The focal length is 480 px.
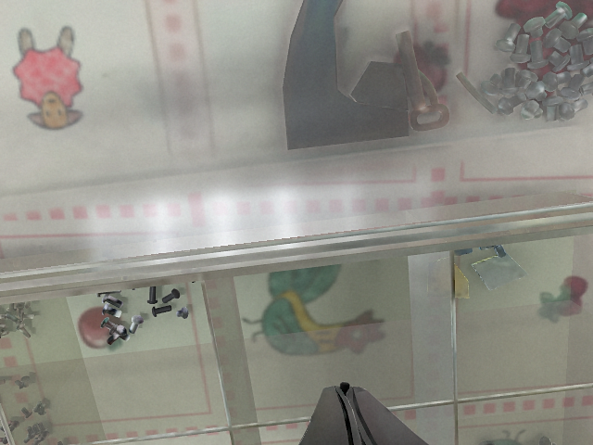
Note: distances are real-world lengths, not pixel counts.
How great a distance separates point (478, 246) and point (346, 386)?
0.043 meters

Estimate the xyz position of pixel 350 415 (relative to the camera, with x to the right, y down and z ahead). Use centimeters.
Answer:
(0.9, 3.2, 7.9)

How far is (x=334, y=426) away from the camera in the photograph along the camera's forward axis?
74 mm

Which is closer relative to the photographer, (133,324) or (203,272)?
(203,272)

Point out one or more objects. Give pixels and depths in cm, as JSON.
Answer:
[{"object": "small screws", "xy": [110, 340], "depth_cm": 15.8}]

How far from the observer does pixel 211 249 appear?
0.352 feet

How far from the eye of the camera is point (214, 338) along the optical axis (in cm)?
11.2

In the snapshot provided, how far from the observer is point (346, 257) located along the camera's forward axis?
0.351 feet

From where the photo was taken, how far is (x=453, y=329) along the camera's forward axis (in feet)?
0.373

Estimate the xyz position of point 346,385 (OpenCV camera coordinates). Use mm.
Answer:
(10, 33, 96)

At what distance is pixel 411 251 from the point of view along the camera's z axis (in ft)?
0.352

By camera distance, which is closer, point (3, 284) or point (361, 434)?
point (361, 434)

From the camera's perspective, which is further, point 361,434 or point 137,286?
point 137,286

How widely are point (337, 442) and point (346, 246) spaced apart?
1.87 inches

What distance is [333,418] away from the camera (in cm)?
7.8

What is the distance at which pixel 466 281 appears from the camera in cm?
15.6

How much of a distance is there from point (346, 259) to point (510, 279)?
78 mm

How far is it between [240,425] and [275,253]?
0.047 meters
